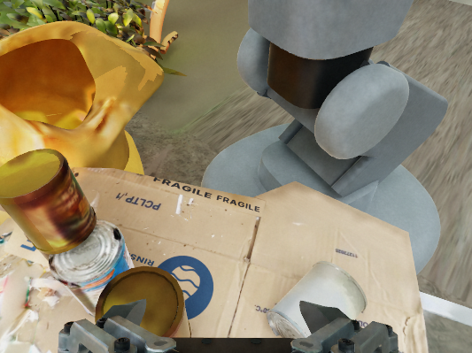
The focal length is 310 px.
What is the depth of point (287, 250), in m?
0.457
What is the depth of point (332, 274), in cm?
36.3
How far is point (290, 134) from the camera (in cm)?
73.2
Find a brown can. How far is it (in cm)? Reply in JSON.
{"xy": [54, 195], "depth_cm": 28.4}
